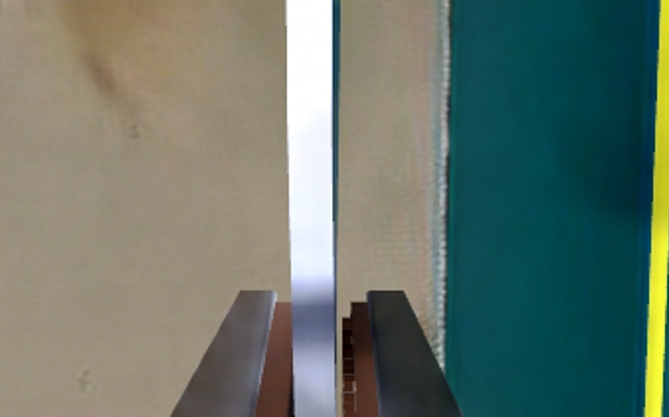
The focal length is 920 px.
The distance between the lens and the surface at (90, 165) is 425mm.
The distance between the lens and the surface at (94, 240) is 430mm.
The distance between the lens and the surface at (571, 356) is 410mm.
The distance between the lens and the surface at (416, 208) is 529mm.
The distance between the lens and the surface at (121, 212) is 436mm.
